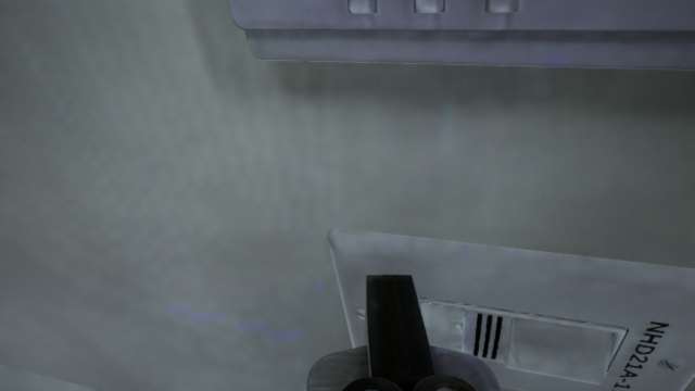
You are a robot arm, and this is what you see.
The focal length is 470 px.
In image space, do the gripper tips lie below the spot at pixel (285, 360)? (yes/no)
No
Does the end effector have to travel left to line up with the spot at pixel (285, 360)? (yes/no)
Yes
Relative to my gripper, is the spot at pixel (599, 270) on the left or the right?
Right
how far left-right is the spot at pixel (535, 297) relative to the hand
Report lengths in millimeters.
Right 45 millimeters
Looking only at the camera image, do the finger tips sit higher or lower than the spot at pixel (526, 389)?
Higher
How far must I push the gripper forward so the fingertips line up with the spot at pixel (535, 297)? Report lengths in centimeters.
1.5 centimeters
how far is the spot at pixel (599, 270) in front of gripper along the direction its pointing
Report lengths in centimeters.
0.8 centimeters
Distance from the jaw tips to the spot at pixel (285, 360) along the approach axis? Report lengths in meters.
0.082 meters
